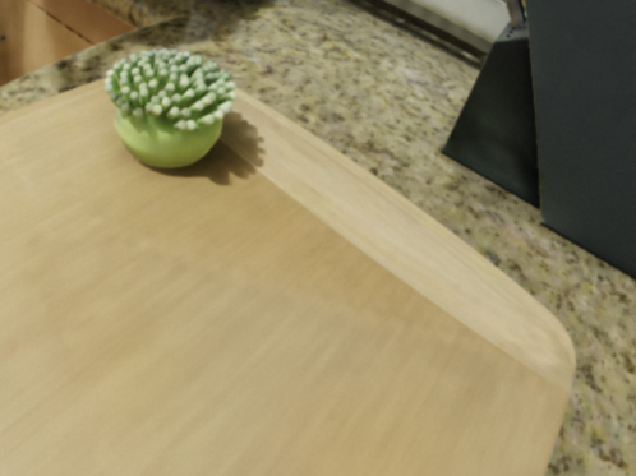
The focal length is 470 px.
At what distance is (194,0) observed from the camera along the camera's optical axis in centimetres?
41.4

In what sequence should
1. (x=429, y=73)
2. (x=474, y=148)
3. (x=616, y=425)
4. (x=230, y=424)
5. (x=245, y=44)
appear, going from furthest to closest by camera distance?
(x=429, y=73) → (x=245, y=44) → (x=474, y=148) → (x=616, y=425) → (x=230, y=424)

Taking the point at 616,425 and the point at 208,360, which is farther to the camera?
the point at 616,425

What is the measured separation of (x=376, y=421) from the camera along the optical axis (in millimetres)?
161

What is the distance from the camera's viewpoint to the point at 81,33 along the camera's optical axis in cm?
50.7

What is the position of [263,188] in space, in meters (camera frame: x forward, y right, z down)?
(0.225, -0.026, -0.023)

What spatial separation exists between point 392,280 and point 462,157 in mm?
175

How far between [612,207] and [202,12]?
0.39 m

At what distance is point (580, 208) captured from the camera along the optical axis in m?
0.30

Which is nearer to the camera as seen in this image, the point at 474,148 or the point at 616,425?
the point at 616,425

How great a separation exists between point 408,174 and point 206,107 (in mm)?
161

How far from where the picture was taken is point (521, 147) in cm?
31.5

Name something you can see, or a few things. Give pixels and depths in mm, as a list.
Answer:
- green round scrubber (152, 110): 186 mm
- black knife block (620, 52): 227 mm

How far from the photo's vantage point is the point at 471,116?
32.0 centimetres

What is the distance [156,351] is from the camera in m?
0.16

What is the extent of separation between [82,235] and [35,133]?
0.231 ft

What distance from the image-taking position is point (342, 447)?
15.2 cm

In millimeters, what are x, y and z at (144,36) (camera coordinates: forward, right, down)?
(347, -148, -157)
